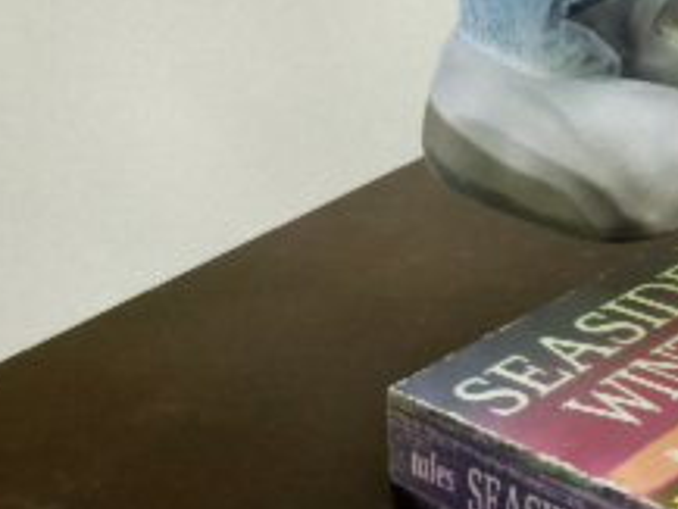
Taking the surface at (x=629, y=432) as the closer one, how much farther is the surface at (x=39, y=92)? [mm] 938
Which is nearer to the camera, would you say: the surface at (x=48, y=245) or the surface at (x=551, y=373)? surface at (x=551, y=373)
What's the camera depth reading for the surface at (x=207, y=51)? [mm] 1088
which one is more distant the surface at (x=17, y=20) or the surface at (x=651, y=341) surface at (x=17, y=20)
